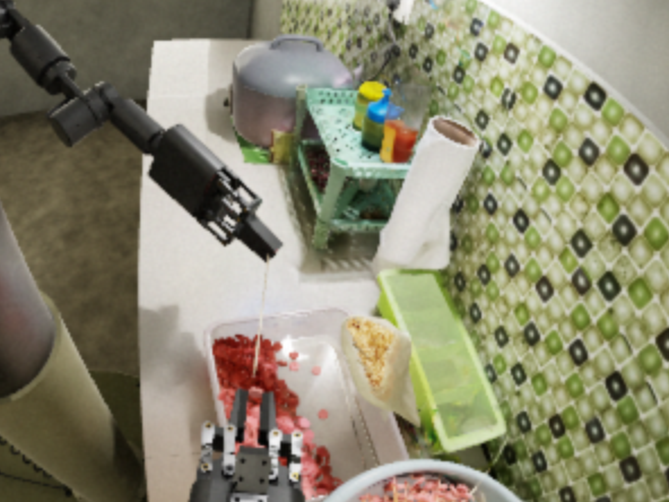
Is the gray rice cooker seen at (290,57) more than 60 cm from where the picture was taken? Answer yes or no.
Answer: Yes
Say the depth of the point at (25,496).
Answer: I'd say 67.6 cm.
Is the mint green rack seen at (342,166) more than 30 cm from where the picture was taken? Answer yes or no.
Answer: Yes
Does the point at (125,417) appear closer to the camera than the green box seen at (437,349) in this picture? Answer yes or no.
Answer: No
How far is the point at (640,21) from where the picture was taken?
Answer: The camera is 36.6 cm from the point at (640,21).
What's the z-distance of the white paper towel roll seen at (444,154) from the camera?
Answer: Looks like 60.1 cm.
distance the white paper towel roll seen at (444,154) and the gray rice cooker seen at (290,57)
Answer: approx 48.4 cm
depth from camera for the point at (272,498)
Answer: The camera is 29.2 cm from the point at (272,498).
